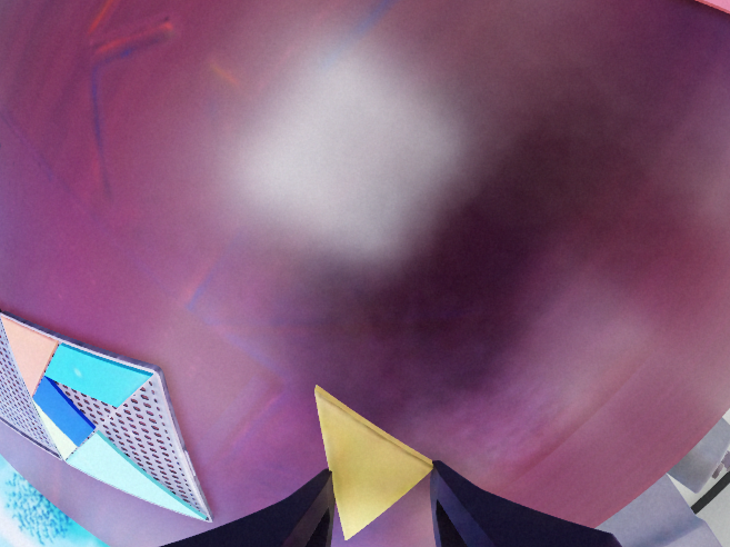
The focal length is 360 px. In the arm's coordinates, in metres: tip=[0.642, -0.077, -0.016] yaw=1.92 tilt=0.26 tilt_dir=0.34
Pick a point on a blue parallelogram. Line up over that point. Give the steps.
Blue parallelogram: pixel (103, 388)
Spot straight below the gripper: (382, 397)
Gap right in the picture ~ -0.154 m
Gap up in the picture ~ -0.014 m, after correcting for the viewing angle (in raw pixels, the point is above the landing spot)
Picture right, in the arm's axes = (cos(yaw), sin(yaw)) = (cos(1.92), sin(1.92)) = (-0.342, 0.940)
Picture up, in the arm's axes = (-sin(yaw), cos(yaw)) = (-0.940, -0.342)
Move = gap right * picture right + gap up * picture up = -0.154 * (-0.342, 0.940) + (-0.014) * (-0.940, -0.342) = (0.066, -0.140) m
Goal = tip + move = (0.642, -0.077) + (0.066, -0.140) = (0.708, -0.217) m
Length of the move = sqrt(0.066**2 + (-0.140)**2) = 0.155 m
Lined up before the move (within 0.02 m)? 0.155 >= 0.02, so no
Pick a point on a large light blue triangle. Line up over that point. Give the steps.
Large light blue triangle: pixel (133, 478)
Spot straight below the gripper: (382, 397)
Gap right in the picture ~ -0.173 m
Gap up in the picture ~ -0.103 m
Picture right, in the arm's axes = (cos(yaw), sin(yaw)) = (cos(1.92), sin(1.92)) = (-0.342, 0.940)
Picture up, in the arm's axes = (-sin(yaw), cos(yaw)) = (-0.940, -0.342)
Move = gap right * picture right + gap up * picture up = -0.173 * (-0.342, 0.940) + (-0.103) * (-0.940, -0.342) = (0.156, -0.127) m
Goal = tip + move = (0.642, -0.077) + (0.156, -0.127) = (0.798, -0.204) m
Length of the move = sqrt(0.156**2 + (-0.127)**2) = 0.201 m
Lined up before the move (within 0.02 m)? 0.201 >= 0.02, so no
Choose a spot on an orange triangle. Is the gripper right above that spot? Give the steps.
Orange triangle: pixel (33, 344)
Spot straight below the gripper: (382, 397)
Gap right in the picture ~ -0.213 m
Gap up in the picture ~ 0.004 m
Picture right, in the arm's axes = (cos(yaw), sin(yaw)) = (cos(1.92), sin(1.92)) = (-0.342, 0.940)
Picture up, in the arm's axes = (-sin(yaw), cos(yaw)) = (-0.940, -0.342)
Move = gap right * picture right + gap up * picture up = -0.213 * (-0.342, 0.940) + 0.004 * (-0.940, -0.342) = (0.069, -0.202) m
Goal = tip + move = (0.642, -0.077) + (0.069, -0.202) = (0.711, -0.279) m
Length of the move = sqrt(0.069**2 + (-0.202)**2) = 0.213 m
Lined up (within 0.02 m)? 0.213 >= 0.02, so no
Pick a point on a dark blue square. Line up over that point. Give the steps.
Dark blue square: pixel (65, 413)
Spot straight below the gripper: (382, 397)
Gap right in the picture ~ -0.213 m
Gap up in the picture ~ -0.051 m
Picture right, in the arm's axes = (cos(yaw), sin(yaw)) = (cos(1.92), sin(1.92)) = (-0.342, 0.940)
Picture up, in the arm's axes = (-sin(yaw), cos(yaw)) = (-0.940, -0.342)
Move = gap right * picture right + gap up * picture up = -0.213 * (-0.342, 0.940) + (-0.051) * (-0.940, -0.342) = (0.121, -0.183) m
Goal = tip + move = (0.642, -0.077) + (0.121, -0.183) = (0.763, -0.260) m
Length of the move = sqrt(0.121**2 + (-0.183)**2) = 0.219 m
Lined up before the move (within 0.02 m)? 0.219 >= 0.02, so no
